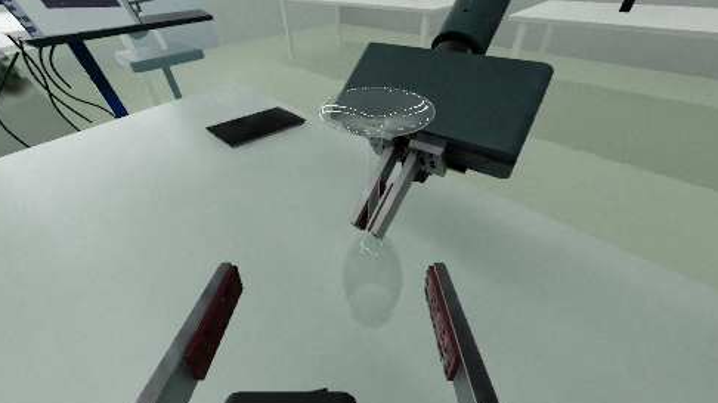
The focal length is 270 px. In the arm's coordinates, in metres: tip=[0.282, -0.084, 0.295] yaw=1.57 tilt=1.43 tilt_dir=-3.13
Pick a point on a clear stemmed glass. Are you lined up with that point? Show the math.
Clear stemmed glass: at (371, 256)
Where the gripper would land if lowered straight down: (350, 401)
Error right in the picture ≈ 0.020 m
Error up in the picture ≈ 0.059 m
Picture right, in the arm's axes = (cos(yaw), sin(yaw)) = (cos(1.57), sin(1.57)) = (0.001, 1.000)
Picture up, in the arm's axes = (-sin(yaw), cos(yaw)) = (-1.000, 0.001)
Move = error right × picture right + error up × picture up = 0.020 × (0.001, 1.000) + 0.059 × (-1.000, 0.001) = (-0.059, 0.020) m
Goal = tip + move = (0.282, -0.084) + (-0.059, 0.020) = (0.223, -0.064) m
Distance to move = √((-0.059)² + 0.020²) = 0.062 m
Lined up (within 0.02 m)? 0.062 ≥ 0.02, so no
